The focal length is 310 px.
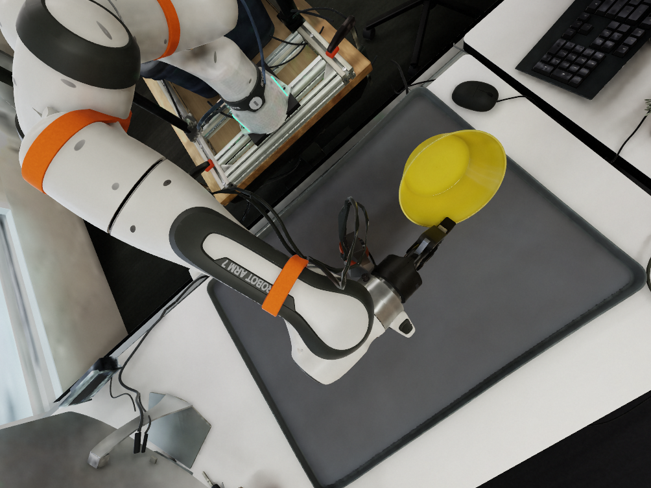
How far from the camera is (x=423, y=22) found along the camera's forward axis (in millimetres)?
1478

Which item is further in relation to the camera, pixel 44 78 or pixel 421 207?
pixel 421 207

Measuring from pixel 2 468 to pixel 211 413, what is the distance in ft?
1.349

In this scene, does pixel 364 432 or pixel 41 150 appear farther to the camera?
pixel 364 432

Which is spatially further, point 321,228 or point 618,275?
point 321,228

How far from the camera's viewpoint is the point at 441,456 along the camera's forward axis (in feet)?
2.102

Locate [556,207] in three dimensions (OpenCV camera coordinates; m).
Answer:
(0.476, -0.076, 0.631)

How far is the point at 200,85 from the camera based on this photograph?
961 mm

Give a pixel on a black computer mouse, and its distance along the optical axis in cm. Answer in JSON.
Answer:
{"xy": [475, 100], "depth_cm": 69.8}

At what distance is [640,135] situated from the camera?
0.591 metres

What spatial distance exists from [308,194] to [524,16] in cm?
65.0

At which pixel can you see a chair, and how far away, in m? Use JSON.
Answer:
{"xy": [458, 6], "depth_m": 1.431}

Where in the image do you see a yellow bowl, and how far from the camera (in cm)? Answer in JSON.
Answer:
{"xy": [428, 195], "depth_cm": 58.2}

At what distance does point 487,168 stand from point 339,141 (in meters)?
1.094

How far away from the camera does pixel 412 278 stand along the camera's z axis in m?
0.491

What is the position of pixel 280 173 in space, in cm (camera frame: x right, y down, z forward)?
(-26.3, -41.0, 178.7)

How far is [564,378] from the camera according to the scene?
1.925 feet

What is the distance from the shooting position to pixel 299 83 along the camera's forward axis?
2.909 ft

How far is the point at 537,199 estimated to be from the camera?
2.123 ft

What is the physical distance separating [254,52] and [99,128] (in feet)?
2.730
